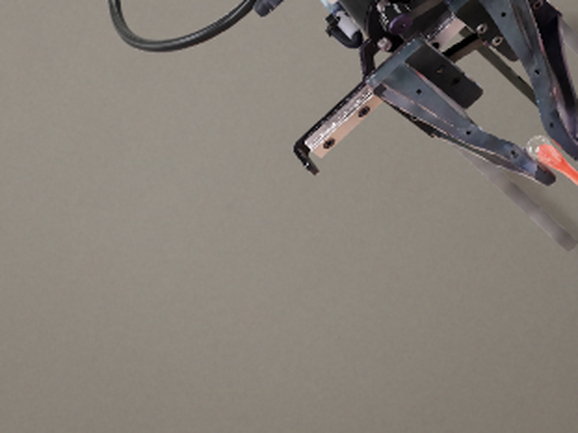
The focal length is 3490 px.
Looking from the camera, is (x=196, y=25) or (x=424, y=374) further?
(x=424, y=374)

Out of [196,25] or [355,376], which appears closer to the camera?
[196,25]

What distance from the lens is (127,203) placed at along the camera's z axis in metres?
2.268

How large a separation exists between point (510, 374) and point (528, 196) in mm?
154

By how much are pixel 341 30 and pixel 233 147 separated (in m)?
0.771

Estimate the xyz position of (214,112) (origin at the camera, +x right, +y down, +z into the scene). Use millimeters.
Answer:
(-48, -67, 2239)

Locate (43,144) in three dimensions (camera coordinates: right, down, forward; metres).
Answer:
(-0.157, -0.046, 2.240)

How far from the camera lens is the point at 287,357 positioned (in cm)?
234.1

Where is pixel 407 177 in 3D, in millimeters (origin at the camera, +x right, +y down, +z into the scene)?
(78, -25, 2277)

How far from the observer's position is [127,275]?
7.535 feet

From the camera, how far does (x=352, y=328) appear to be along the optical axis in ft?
7.655

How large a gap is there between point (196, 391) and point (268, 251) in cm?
11.8

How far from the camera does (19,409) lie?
234.3cm

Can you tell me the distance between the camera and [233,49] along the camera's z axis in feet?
7.273

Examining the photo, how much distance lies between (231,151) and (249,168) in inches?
0.70

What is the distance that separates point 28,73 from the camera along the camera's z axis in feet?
7.260

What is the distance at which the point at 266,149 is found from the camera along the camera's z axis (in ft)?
7.404

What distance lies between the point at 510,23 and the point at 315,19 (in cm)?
79.5

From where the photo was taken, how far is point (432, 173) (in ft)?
7.471

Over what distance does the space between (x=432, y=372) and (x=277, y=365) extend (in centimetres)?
10.5
